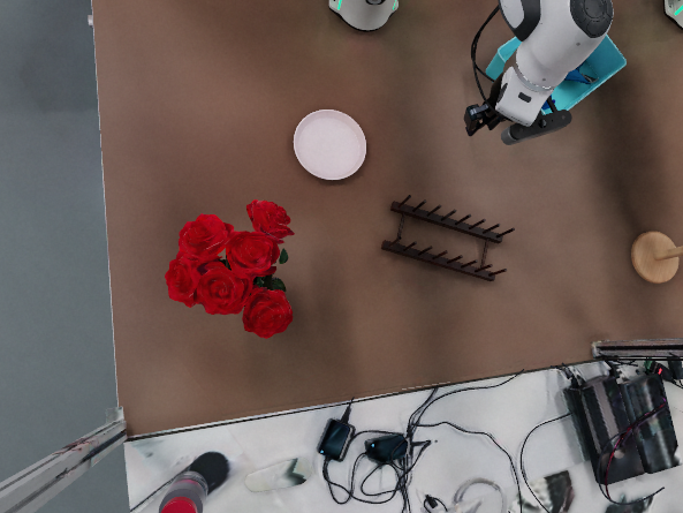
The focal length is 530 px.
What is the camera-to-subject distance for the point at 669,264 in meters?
1.451

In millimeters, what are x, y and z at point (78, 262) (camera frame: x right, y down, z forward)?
(-918, 22, 1877)

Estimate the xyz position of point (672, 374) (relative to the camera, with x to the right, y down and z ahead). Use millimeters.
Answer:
(901, 321, 1390)

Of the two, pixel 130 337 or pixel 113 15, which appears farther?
pixel 113 15

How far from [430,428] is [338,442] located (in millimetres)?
236

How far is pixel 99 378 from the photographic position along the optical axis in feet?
5.974

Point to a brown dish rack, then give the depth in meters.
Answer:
(410, 210), 1.326 meters

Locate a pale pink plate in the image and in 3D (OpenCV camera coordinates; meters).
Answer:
[339, 137], at (-0.005, -0.301, 1.347)

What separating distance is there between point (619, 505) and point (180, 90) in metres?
1.520

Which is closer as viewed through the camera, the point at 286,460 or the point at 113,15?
the point at 286,460

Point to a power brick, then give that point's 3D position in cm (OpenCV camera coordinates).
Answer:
(338,429), at (-0.7, 39.6, 119.3)

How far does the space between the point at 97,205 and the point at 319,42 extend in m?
1.046

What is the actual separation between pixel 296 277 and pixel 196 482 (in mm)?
492

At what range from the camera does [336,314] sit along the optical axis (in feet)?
4.164

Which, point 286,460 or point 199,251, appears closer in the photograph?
point 199,251

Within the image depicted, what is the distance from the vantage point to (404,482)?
1.211m

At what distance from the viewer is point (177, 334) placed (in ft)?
3.924

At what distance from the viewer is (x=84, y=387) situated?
1808 mm

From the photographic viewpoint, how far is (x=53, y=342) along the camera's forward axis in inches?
71.50

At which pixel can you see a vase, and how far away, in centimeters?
(226, 294), 85.5 centimeters

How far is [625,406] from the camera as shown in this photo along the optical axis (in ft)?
4.433
